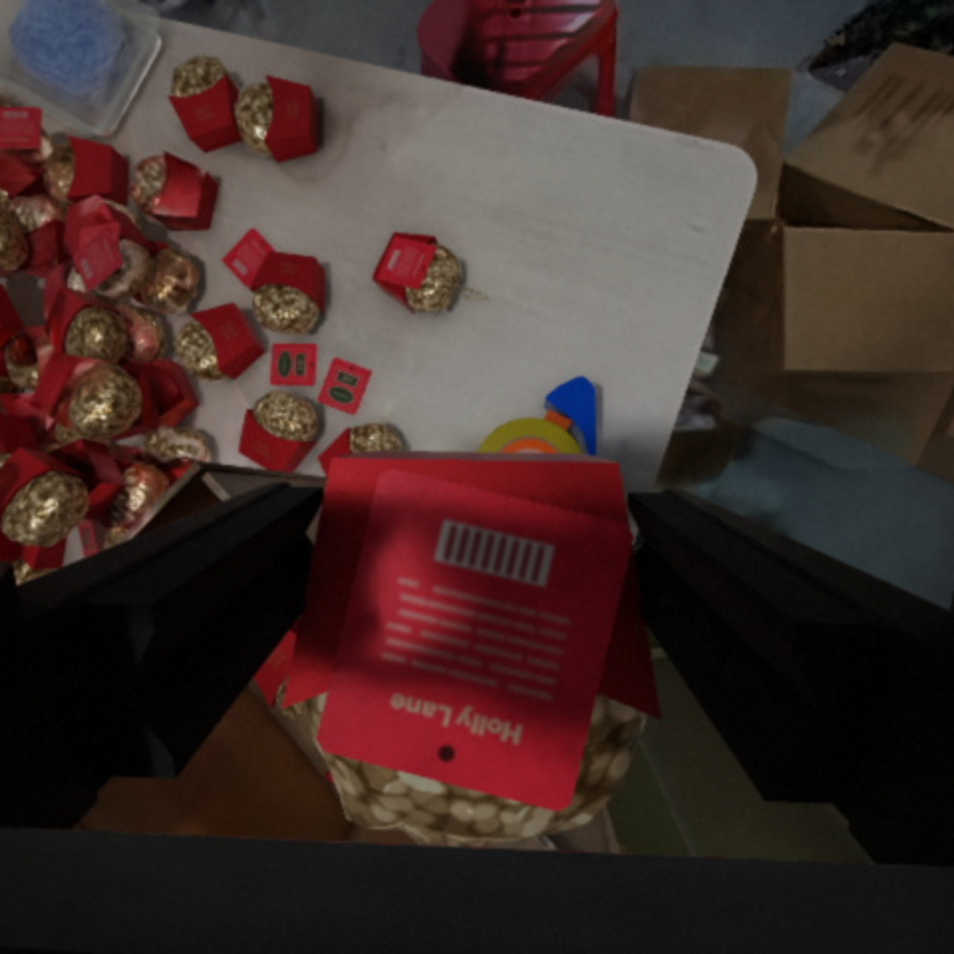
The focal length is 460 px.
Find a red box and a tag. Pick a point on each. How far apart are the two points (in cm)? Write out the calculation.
Red box: pixel (32, 489), depth ~ 41.6 cm
Tag: pixel (340, 374), depth ~ 53.7 cm
Gap across the image ~ 28.0 cm
Depth gap = 53.7 - 41.6 = 12.1 cm
Total distance = sqrt(gap across the image**2 + depth gap**2) = sqrt(28.0**2 + 12.1**2) = 30.5 cm
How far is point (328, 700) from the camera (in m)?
0.088
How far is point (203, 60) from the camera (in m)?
0.526
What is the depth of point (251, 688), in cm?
53.8
